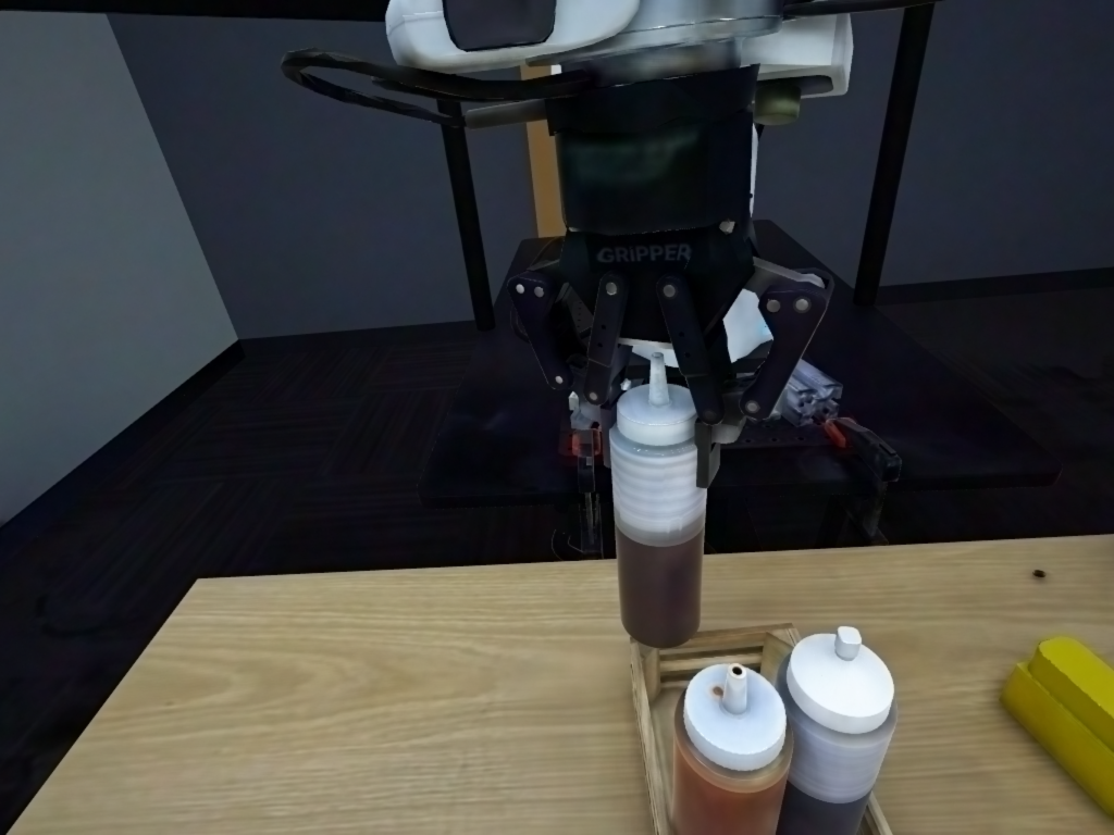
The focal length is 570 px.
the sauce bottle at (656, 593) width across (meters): 0.046
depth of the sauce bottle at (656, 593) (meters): 0.306
